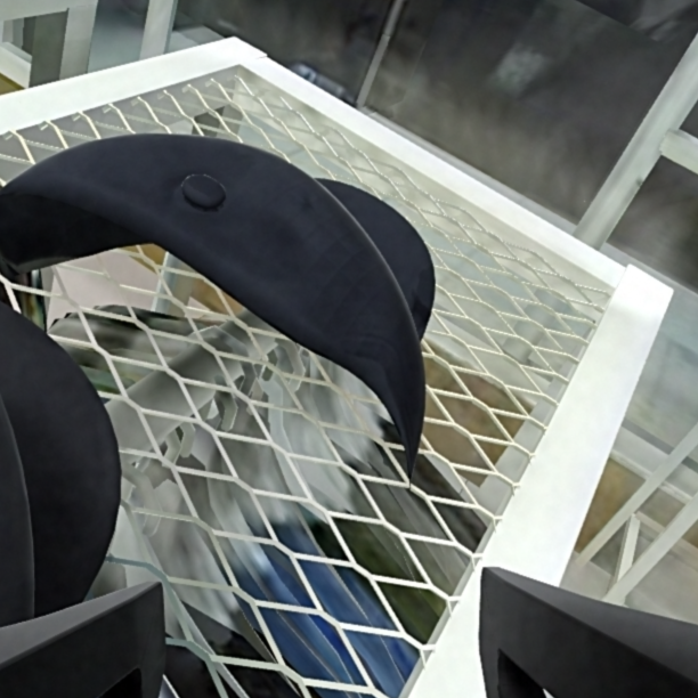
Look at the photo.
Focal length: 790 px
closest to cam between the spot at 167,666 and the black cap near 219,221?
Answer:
Pretty sure it's the black cap near 219,221.
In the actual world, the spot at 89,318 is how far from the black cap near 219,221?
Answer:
About 17 in.
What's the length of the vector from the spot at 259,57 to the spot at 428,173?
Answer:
Approximately 7 in.
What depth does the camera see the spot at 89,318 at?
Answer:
Roughly 27 in.
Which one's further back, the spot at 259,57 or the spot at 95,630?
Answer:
The more distant is the spot at 259,57.
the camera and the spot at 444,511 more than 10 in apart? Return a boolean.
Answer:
True
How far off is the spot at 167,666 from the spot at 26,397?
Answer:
About 10 in apart.
